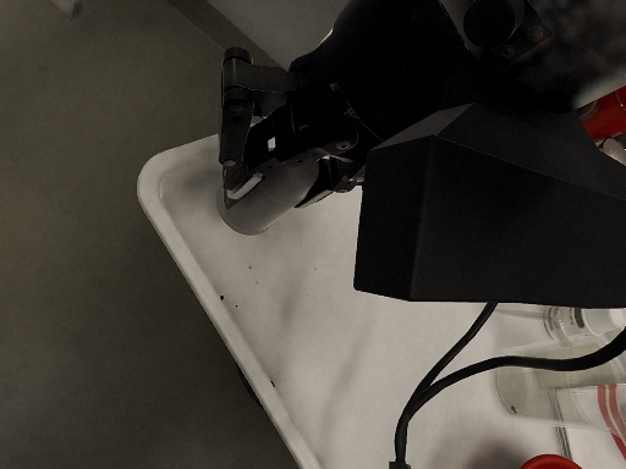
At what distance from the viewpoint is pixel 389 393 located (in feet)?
1.240

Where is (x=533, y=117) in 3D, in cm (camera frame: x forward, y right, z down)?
(13.8, 6.6, -3.5)

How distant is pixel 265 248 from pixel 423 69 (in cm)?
23.4

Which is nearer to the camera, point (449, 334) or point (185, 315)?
point (449, 334)

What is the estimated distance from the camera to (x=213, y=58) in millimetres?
1300

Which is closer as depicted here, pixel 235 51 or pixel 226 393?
pixel 235 51

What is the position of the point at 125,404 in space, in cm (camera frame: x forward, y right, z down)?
(92.4, -37.7, 34.3)

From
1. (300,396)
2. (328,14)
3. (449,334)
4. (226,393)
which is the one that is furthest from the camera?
(328,14)

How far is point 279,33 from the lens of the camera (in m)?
1.206

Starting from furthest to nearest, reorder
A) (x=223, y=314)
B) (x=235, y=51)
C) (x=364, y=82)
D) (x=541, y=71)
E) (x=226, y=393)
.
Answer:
(x=226, y=393) → (x=223, y=314) → (x=235, y=51) → (x=364, y=82) → (x=541, y=71)

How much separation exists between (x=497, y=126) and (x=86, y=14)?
1288mm

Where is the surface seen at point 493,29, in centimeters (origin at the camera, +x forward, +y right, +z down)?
(11.0, 4.3, -4.9)

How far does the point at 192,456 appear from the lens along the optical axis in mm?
962

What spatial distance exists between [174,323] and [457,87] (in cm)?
98.9

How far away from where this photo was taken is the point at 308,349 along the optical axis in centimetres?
35.0

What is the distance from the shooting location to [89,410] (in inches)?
34.98

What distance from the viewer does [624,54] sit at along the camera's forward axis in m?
0.116

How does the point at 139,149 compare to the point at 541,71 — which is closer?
the point at 541,71

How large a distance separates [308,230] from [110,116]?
35.14 inches

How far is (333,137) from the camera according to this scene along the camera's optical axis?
0.198 metres

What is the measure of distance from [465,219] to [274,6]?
3.928ft

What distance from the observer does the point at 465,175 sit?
0.103 meters

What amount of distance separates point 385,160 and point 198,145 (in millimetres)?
241
